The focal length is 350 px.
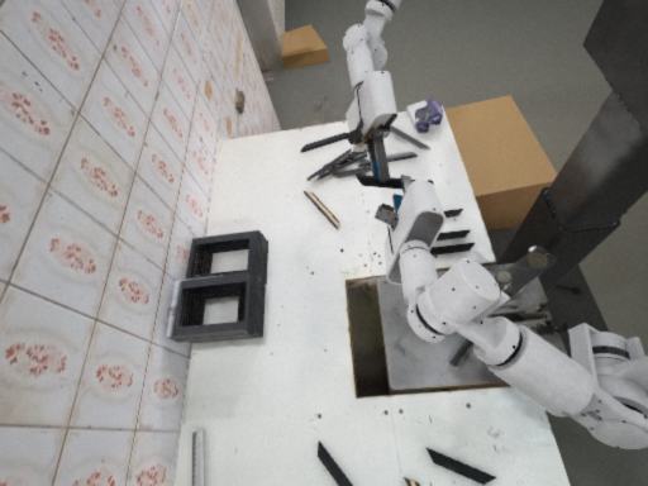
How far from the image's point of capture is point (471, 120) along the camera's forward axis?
1.63 metres

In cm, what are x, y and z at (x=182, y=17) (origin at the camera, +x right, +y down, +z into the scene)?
(-40.8, -65.4, 102.5)

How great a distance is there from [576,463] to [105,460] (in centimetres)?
157.1

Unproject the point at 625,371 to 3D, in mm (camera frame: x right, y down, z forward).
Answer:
(385, 164, 452)

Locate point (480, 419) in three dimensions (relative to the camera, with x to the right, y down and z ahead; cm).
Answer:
(29.8, 33.7, 67.6)

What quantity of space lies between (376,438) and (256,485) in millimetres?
248

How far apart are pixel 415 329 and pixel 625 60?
0.56 m

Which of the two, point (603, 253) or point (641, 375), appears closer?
point (641, 375)

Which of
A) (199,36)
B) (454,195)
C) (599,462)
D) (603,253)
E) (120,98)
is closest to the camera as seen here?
(120,98)

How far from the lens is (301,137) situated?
3.732ft

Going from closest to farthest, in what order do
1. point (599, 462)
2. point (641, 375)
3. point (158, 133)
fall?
point (641, 375) < point (158, 133) < point (599, 462)

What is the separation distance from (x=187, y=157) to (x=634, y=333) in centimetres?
186.7

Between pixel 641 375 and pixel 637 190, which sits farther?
pixel 637 190

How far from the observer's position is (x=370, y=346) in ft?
5.39

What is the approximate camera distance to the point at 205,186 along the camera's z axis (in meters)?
1.03

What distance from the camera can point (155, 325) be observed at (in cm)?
71.1

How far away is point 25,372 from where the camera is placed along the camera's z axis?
1.443ft

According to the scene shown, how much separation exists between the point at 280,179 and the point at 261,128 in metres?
0.84

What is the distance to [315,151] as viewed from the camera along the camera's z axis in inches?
43.11

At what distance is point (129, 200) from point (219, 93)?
72.0 cm

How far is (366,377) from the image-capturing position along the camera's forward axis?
1.58 metres

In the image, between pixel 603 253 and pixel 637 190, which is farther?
pixel 603 253

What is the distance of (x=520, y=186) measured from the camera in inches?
55.94
